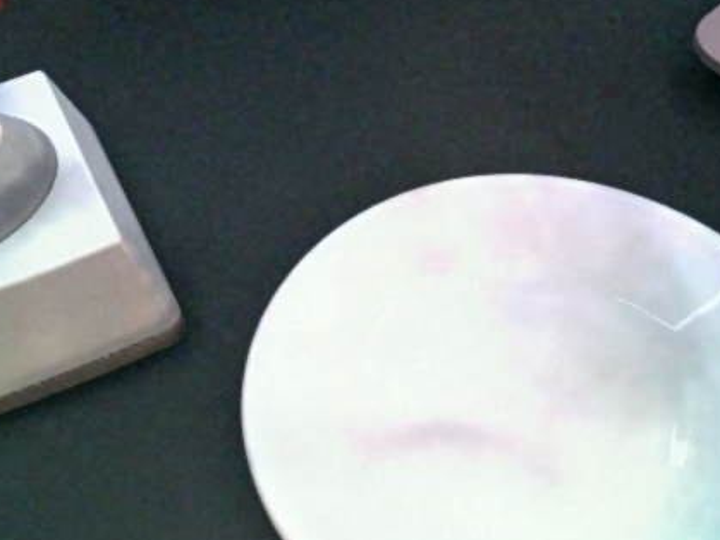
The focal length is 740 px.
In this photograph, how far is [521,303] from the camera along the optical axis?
0.146 m

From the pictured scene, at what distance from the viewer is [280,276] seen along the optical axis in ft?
0.523

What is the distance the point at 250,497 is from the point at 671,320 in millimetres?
84

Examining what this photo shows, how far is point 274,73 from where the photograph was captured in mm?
211

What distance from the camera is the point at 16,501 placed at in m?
0.127

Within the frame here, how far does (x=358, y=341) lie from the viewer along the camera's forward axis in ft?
0.461

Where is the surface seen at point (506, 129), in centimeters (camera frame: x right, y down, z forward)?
(3.7, -3.5, 18.8)

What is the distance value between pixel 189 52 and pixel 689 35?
14.3 cm

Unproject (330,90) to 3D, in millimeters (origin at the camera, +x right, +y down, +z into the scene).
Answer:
(-8, -49, 204)

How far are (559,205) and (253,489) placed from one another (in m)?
0.083

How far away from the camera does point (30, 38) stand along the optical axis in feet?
0.766

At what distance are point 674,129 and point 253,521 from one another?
0.136 meters

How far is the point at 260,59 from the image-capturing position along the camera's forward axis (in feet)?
0.710

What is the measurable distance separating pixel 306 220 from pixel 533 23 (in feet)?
0.329

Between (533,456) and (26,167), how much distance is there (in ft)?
0.352

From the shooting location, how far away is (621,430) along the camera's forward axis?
12.6cm

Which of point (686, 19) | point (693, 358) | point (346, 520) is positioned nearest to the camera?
point (346, 520)

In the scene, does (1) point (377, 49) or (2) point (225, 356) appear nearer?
(2) point (225, 356)

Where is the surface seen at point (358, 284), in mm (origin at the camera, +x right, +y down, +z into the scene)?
(0, 3, 146)

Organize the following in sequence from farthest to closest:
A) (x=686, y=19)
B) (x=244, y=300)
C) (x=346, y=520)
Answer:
(x=686, y=19)
(x=244, y=300)
(x=346, y=520)

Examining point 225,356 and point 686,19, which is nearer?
point 225,356

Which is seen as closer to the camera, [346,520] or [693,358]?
[346,520]

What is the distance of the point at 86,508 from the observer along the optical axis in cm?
12.6
